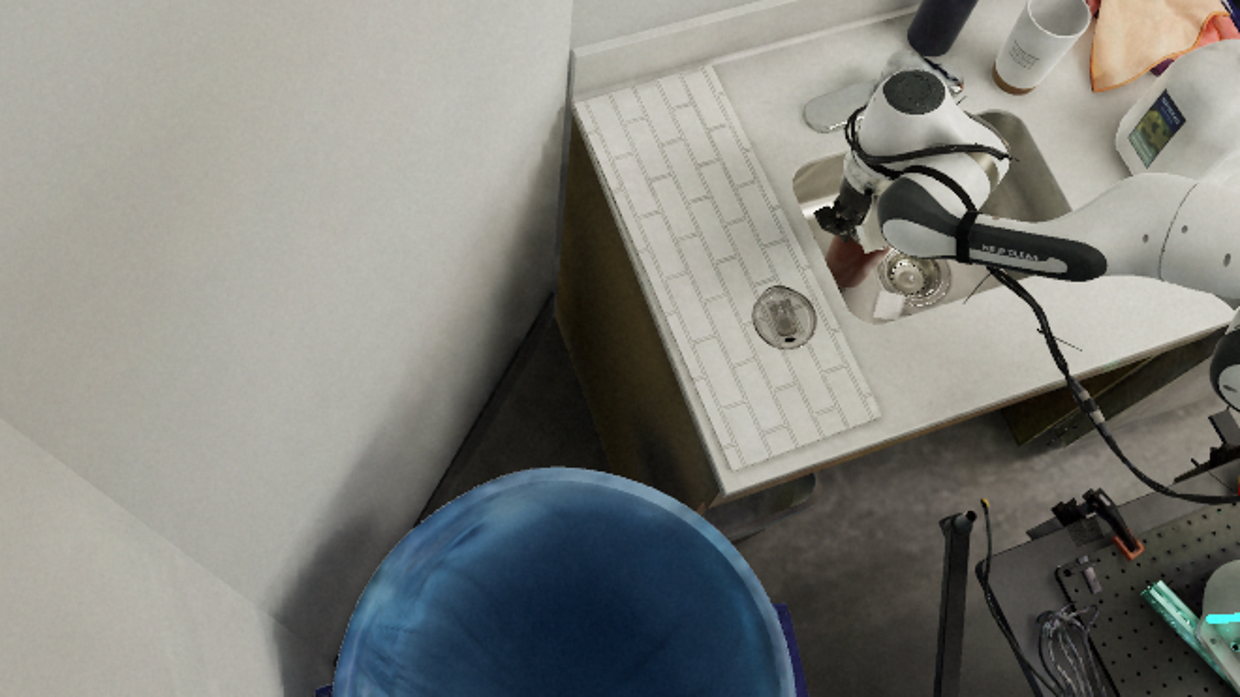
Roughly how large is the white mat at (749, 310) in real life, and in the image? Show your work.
True size ≈ 58.1 cm
Edges: (650, 80), (807, 445)
Apparent size = √((807 - 650)² + (445 - 80)²) = 397 px
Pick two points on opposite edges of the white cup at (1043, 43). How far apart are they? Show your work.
True size ≈ 8.0 cm
Edges: (1012, 26), (1062, 54)
Apparent size = √((1062 - 1012)² + (54 - 26)²) = 57 px
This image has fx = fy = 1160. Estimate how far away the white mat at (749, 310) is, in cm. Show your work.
Depth = focal length × true size / apparent size = 1160 × 58.1 / 397 = 169.8 cm
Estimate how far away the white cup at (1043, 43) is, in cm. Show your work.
Depth = focal length × true size / apparent size = 1160 × 8.0 / 57 = 162.8 cm
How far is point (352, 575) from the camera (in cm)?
188.7
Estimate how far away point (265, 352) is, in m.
1.094
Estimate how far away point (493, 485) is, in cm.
151.2
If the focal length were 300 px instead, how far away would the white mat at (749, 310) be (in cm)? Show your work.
Depth = focal length × true size / apparent size = 300 × 58.1 / 397 = 43.9 cm
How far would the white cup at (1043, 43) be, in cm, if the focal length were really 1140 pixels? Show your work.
Depth = focal length × true size / apparent size = 1140 × 8.0 / 57 = 160.0 cm
